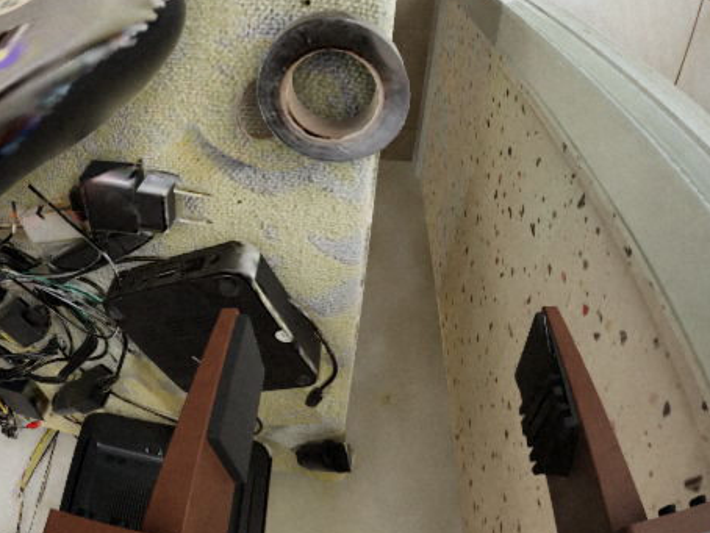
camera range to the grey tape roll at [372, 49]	17.4 centimeters.
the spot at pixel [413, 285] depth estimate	83.8 centimeters.
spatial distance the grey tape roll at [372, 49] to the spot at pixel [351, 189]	9.1 centimeters.
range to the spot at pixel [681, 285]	17.1 centimeters.
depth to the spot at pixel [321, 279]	30.1 centimeters.
